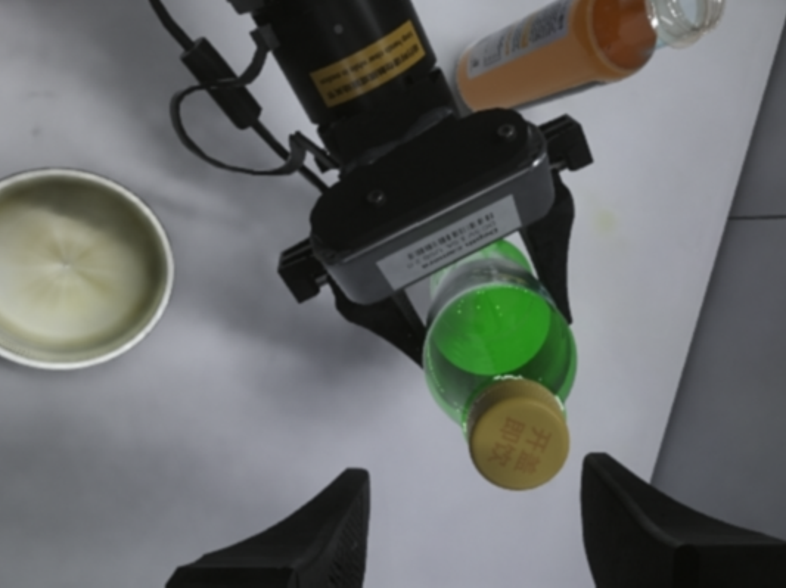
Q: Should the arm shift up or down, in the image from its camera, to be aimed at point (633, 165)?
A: Up
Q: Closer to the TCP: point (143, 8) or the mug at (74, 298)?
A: The mug at (74, 298)
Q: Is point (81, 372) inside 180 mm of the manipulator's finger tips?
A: No
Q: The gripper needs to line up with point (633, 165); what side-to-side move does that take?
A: Right: 136 mm
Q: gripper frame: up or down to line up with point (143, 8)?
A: Up
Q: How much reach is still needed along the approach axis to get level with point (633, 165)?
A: Approx. 403 mm
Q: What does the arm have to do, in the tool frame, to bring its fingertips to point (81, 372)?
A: Left: 206 mm; down: 33 mm; forward: 192 mm
